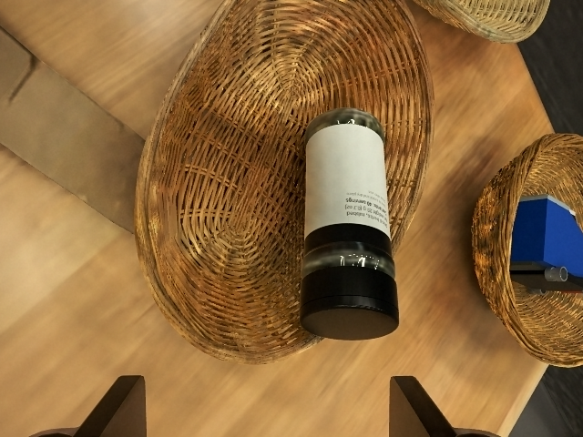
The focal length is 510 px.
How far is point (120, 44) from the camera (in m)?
0.27
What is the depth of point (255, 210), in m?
0.30
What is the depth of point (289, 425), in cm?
32.6
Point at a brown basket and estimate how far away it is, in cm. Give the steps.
Pixel: (497, 291)
Opposite edges: (549, 134), (549, 363)
Size in pixels = 363 − 134 = 229 px
Physical size ≈ 17.0 cm
Depth = focal length × physical size ÷ size in pixels = 510 × 17.0 ÷ 229 = 37.9 cm
